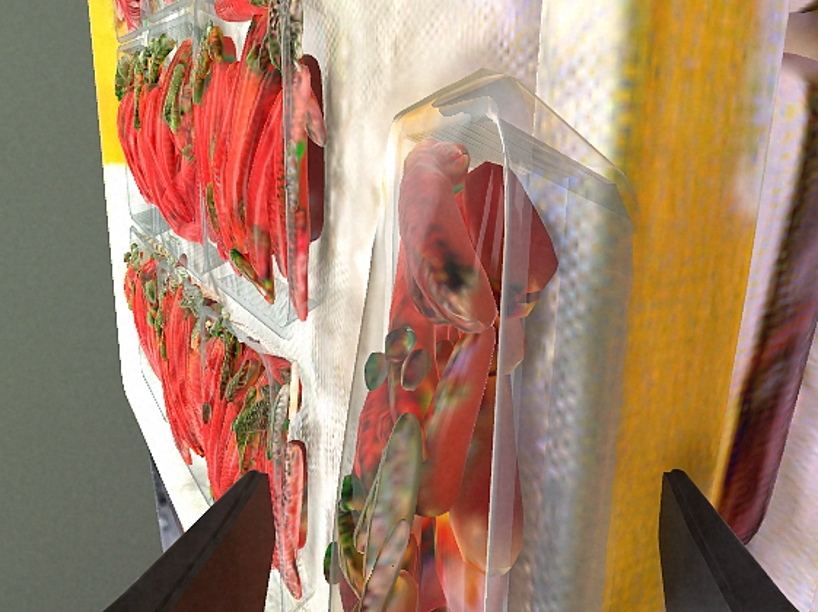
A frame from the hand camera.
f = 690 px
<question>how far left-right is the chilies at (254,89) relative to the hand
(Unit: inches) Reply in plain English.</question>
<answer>Lining my fingers up with the chilies at (254,89) takes a sideways move of 3.2 inches left.</answer>
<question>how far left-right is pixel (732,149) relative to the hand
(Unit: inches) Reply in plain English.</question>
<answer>Lining my fingers up with pixel (732,149) takes a sideways move of 1.6 inches right.</answer>
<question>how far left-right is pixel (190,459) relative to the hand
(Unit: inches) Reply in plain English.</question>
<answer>Lining my fingers up with pixel (190,459) takes a sideways move of 7.7 inches left.</answer>
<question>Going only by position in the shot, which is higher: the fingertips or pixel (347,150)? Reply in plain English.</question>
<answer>Pixel (347,150) is higher in the shot.</answer>
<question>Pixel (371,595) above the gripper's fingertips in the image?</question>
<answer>No.</answer>
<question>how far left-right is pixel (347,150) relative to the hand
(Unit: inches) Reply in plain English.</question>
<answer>Lining my fingers up with pixel (347,150) takes a sideways move of 1.8 inches left.</answer>
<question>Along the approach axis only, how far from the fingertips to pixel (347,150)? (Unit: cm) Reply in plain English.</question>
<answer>The forward offset of pixel (347,150) from the gripper's fingertips along the approach axis is 14.7 centimetres.</answer>
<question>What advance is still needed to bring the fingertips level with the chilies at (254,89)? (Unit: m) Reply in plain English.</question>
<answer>Depth-wise, along the approach, the chilies at (254,89) lies in front of the fingers by 0.164 metres.</answer>
